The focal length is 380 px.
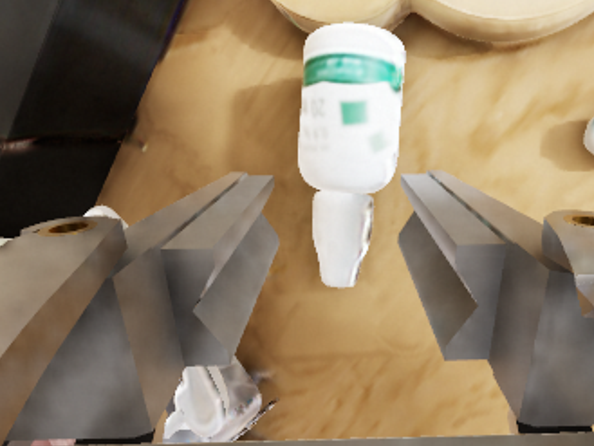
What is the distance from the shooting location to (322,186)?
0.383 feet

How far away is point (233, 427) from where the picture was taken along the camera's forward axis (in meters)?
0.12

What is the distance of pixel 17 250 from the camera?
0.143 feet

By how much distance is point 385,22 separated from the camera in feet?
0.41

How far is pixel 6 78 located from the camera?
0.452ft

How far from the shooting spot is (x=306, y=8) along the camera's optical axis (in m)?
0.13

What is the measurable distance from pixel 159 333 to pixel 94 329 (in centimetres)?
1.0

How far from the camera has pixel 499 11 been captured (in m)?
0.10

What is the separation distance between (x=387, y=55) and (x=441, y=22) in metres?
0.03

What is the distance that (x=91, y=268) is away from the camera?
0.134ft

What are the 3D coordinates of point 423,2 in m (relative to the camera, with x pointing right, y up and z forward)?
(0.041, 0.068, 0.118)

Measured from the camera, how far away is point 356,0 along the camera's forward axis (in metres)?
0.12

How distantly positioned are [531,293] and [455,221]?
21 millimetres

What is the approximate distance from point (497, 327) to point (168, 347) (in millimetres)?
51

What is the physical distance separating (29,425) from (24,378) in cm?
3.6

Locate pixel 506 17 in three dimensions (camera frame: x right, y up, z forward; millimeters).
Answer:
(61, 59, 105)

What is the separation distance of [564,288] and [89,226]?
58mm

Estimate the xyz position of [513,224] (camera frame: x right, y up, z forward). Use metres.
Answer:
(0.036, 0.000, 0.057)
